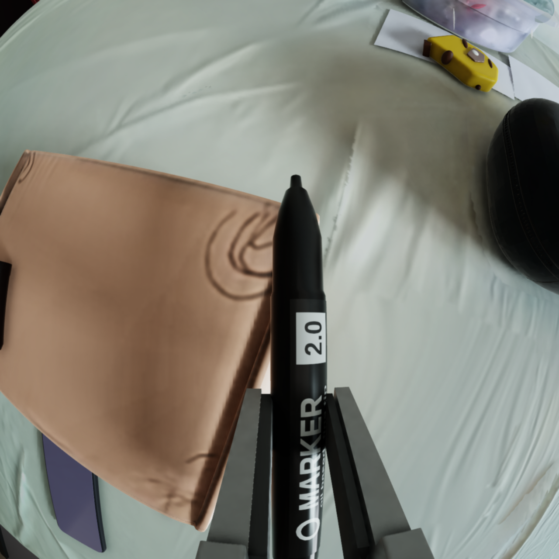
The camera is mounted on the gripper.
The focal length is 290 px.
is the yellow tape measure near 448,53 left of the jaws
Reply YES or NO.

NO.

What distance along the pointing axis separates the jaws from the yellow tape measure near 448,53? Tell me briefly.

To be level with the yellow tape measure near 448,53, the gripper must still advance 8.6in.

